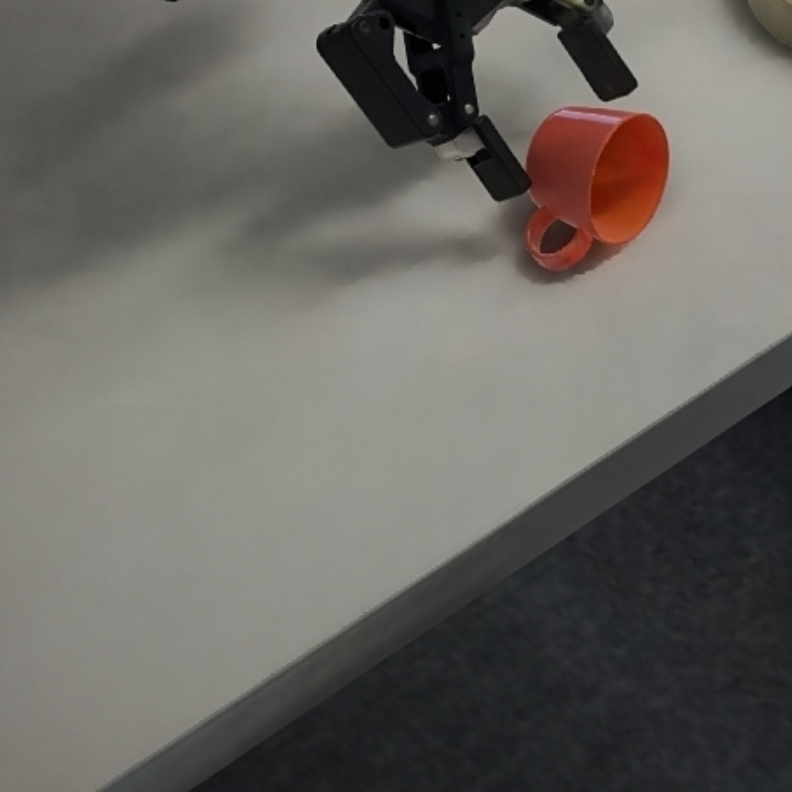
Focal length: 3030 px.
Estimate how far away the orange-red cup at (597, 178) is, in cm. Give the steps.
True span ~ 5.6 cm
Edges: (597, 108), (597, 239)
Span in the image = 239 - 108 = 131 px
Depth = focal length * true span / span in the image = 3030 * 5.6 / 131 = 129.5 cm
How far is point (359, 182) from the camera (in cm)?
132.8
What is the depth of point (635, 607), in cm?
210.4
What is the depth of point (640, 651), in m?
2.076
